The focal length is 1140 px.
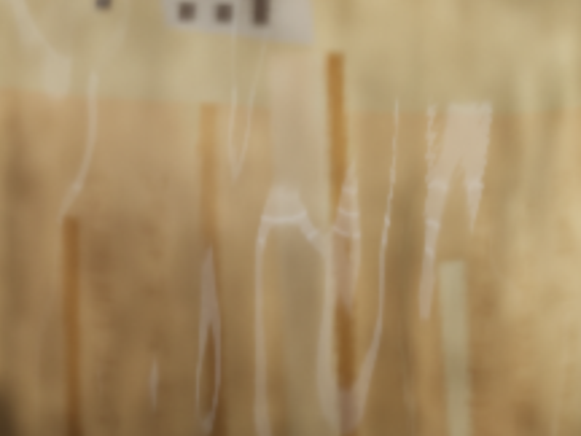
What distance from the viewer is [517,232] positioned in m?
0.122

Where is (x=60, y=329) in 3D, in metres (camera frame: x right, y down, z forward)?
(-0.024, 0.012, 0.124)

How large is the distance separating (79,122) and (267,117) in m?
0.020

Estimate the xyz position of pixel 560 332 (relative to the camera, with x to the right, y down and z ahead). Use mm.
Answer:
(29, 12, 125)

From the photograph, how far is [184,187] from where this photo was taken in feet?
0.389

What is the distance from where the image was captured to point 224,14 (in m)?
0.122

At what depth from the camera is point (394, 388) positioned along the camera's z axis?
0.122 m

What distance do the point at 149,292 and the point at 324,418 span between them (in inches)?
0.90

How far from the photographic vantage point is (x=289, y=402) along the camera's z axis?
12.2 cm

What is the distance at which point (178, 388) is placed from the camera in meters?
0.123

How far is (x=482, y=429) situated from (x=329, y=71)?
0.042 metres

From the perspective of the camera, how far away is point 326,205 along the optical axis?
0.117 meters

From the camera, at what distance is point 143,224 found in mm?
119

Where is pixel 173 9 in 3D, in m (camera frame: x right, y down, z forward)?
(-0.013, -0.022, 0.122)

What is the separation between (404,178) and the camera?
11.8 centimetres
